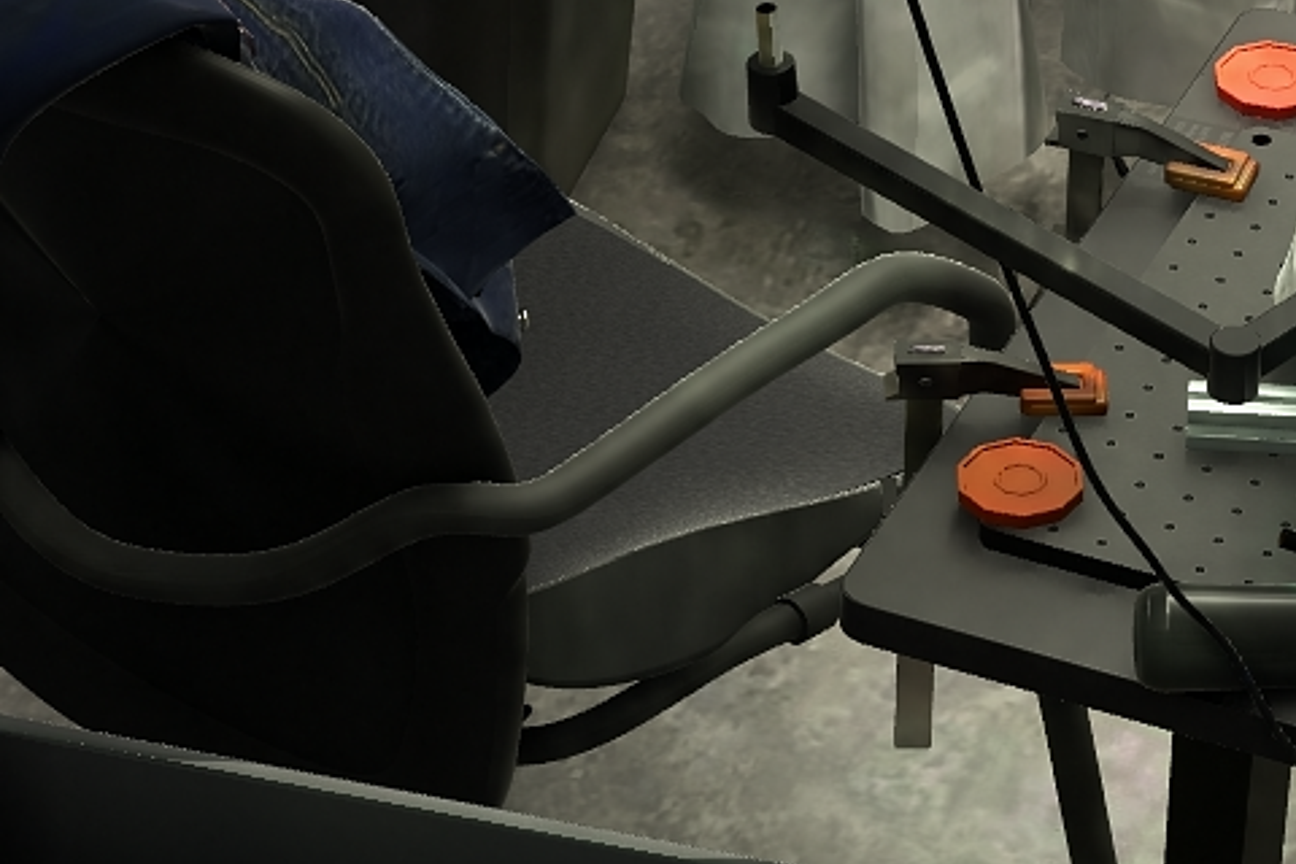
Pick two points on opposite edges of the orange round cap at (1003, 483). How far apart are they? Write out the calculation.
Physical size ≈ 6.2 cm
Edge pixels: (955, 483), (1082, 483)
Size in pixels = 1082 − 955 = 127 px
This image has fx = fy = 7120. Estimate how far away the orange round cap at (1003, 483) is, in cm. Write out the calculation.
Depth = focal length × physical size / size in pixels = 7120 × 6.2 / 127 = 347.6 cm
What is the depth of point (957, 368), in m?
3.515
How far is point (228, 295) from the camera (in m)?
3.596
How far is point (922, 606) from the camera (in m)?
3.425
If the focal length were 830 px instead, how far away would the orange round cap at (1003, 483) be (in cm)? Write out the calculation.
Depth = focal length × physical size / size in pixels = 830 × 6.2 / 127 = 40.5 cm
